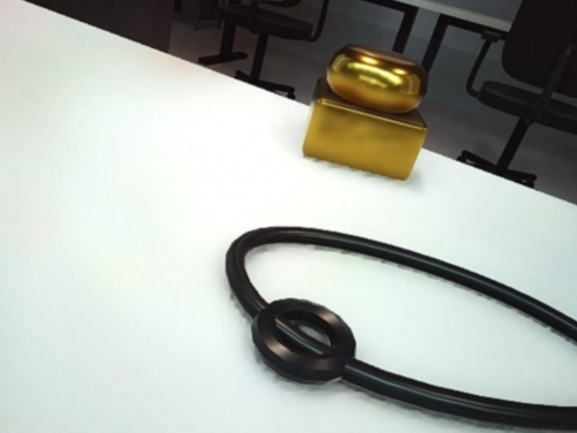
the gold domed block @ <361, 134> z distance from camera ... 21 cm
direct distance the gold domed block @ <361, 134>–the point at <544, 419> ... 13 cm
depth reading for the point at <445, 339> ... 13 cm
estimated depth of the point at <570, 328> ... 14 cm
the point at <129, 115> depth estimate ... 21 cm
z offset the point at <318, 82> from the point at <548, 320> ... 9 cm
